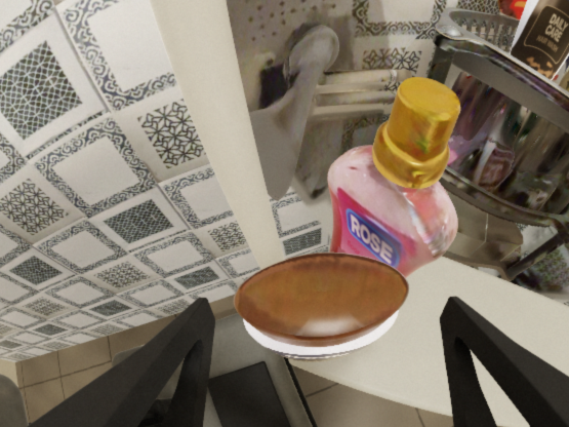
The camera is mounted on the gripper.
Prompt: I wonder if the spot at pixel (203, 392) is further away from the camera than the grey bathroom fixture at (281, 158).
Response: nope

Prompt: In three-dimensional space, how far apart are the grey bathroom fixture at (281, 158) and the spot at pixel (379, 258)?
Response: roughly 25.0 cm

Prompt: From where this photo was taken, how far away is the spot at pixel (292, 336)?
Response: roughly 10.2 cm

Prompt: If I'm looking through this camera, how far away is the spot at pixel (499, 250)?
Response: roughly 47.9 cm

Prompt: Judging by depth only, is the spot at pixel (353, 293) nearer to the viewer than the spot at pixel (379, 258)?
Response: yep

